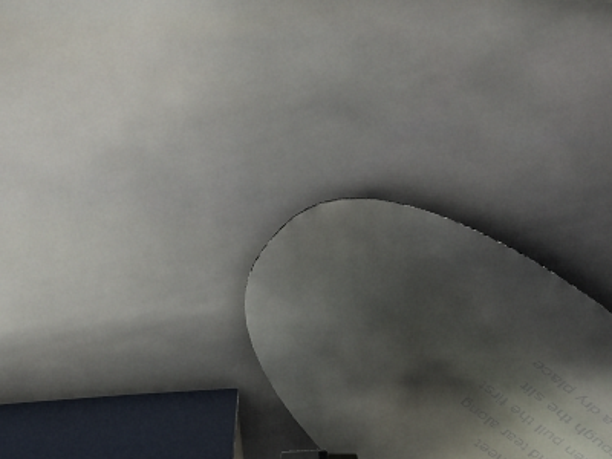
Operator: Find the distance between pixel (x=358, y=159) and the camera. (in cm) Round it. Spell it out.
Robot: sixteen centimetres
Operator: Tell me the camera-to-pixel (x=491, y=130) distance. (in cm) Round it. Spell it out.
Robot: fifteen centimetres
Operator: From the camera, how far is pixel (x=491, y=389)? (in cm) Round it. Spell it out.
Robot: seventeen centimetres
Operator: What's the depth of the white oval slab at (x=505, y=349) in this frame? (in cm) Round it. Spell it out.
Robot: seventeen centimetres
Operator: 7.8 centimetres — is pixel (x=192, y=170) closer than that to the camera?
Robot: no
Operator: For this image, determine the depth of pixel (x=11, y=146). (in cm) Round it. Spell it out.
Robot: fifteen centimetres
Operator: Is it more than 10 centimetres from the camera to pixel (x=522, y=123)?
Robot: yes
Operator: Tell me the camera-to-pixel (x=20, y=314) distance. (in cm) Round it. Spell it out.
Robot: seventeen centimetres
